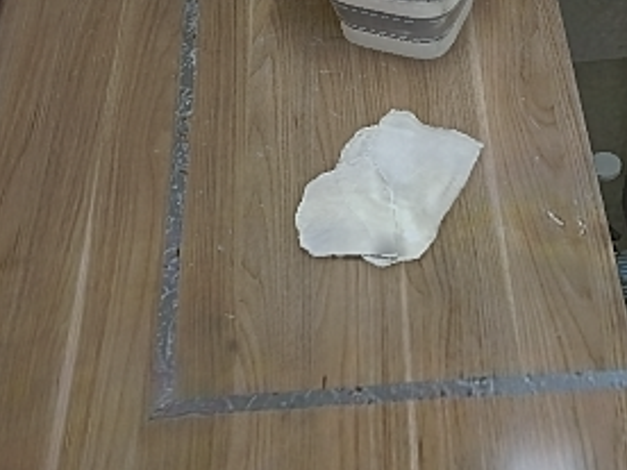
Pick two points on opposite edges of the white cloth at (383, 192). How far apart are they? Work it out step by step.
Real size ≈ 13.4 cm
Endpoints: (334, 169), (442, 220)
Size in pixels = √((442 − 334)² + (220 − 169)²) = 119 px
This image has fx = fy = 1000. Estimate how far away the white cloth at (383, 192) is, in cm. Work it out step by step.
Depth = focal length × real size ÷ size in pixels = 1000 × 13.4 ÷ 119 = 112.6 cm
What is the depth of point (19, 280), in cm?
107.9
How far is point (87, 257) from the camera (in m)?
1.089
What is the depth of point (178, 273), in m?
1.065
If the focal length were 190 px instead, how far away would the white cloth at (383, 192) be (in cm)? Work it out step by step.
Depth = focal length × real size ÷ size in pixels = 190 × 13.4 ÷ 119 = 21.4 cm
